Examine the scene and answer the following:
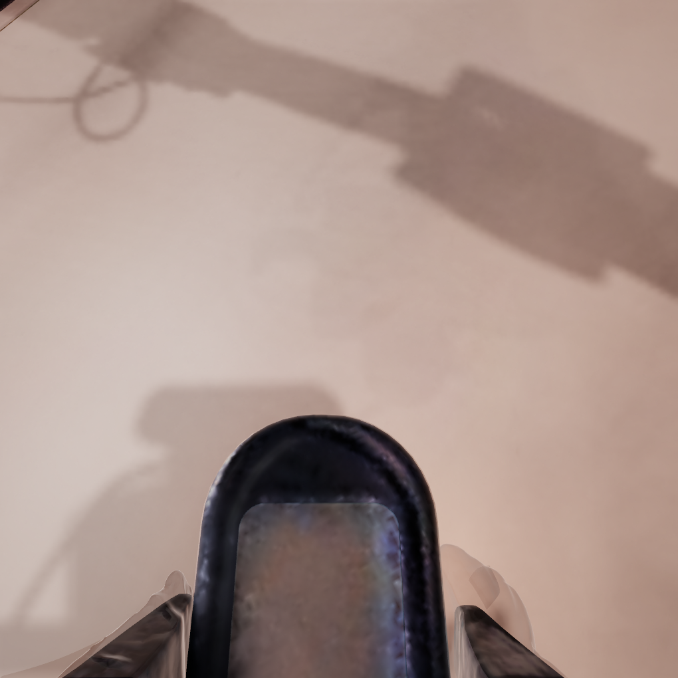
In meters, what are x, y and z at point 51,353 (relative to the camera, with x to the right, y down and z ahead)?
(-0.132, 0.007, 0.211)

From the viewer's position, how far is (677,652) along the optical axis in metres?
0.167

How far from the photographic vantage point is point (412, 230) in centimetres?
23.9

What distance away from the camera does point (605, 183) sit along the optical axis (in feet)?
0.826

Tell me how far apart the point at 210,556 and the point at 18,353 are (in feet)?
0.641

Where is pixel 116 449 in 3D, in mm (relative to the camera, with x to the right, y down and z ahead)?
(-94, 47, 194)

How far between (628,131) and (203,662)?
32.2 centimetres

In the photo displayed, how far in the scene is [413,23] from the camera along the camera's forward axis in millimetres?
303

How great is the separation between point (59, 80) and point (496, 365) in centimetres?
30.4

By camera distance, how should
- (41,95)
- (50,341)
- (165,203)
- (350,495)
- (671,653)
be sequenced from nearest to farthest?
(350,495)
(671,653)
(50,341)
(165,203)
(41,95)

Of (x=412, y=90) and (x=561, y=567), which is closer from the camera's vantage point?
(x=561, y=567)

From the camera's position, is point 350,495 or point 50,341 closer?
point 350,495

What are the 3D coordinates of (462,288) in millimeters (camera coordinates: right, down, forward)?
(60, -24, 225)

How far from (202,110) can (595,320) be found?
244mm

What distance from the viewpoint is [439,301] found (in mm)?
223

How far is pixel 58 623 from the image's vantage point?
0.555ft

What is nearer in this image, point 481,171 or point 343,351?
point 343,351

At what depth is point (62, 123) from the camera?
0.875 feet

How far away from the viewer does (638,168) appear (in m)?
0.256

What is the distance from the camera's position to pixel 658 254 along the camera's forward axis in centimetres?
23.4

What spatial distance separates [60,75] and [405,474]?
33.3 centimetres

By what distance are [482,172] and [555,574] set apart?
0.198 m

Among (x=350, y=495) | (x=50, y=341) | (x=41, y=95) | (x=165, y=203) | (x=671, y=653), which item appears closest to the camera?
(x=350, y=495)
